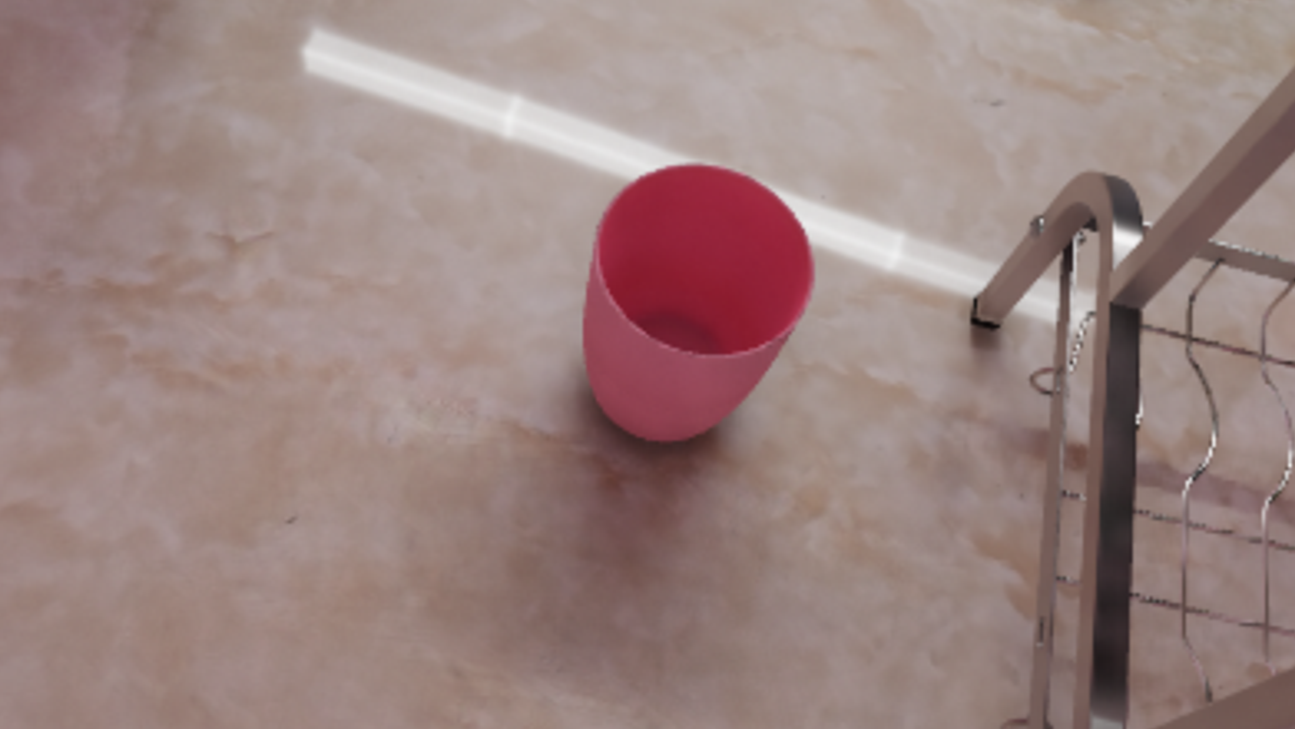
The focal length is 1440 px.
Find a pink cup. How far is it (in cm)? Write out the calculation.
Pixel: (660, 289)
Opposite edges: (674, 440), (720, 166)
Size in pixels = √((720 − 674)² + (440 − 166)²) = 278 px
Real size ≈ 10.8 cm
Depth = focal length × real size ÷ size in pixels = 1440 × 10.8 ÷ 278 = 55.9 cm
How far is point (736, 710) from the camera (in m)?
0.535
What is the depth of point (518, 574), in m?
0.541
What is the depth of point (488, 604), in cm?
53.3
